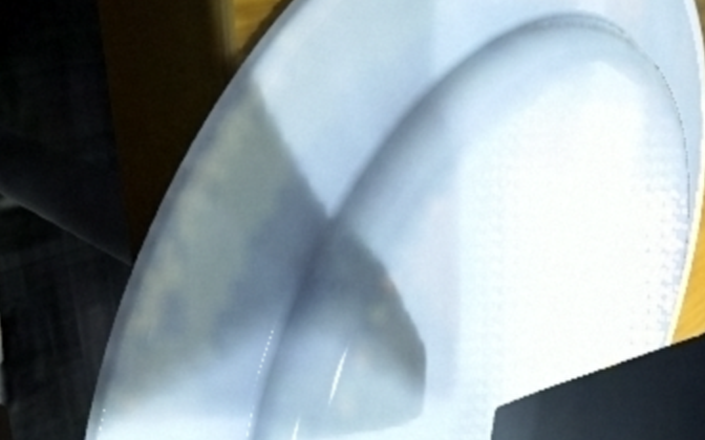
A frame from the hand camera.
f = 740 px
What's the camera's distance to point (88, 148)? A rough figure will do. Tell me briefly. Close to 0.92 metres.
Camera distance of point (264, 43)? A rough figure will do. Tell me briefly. Depth: 0.09 metres.
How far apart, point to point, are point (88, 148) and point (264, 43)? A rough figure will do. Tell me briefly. 0.90 metres or so.
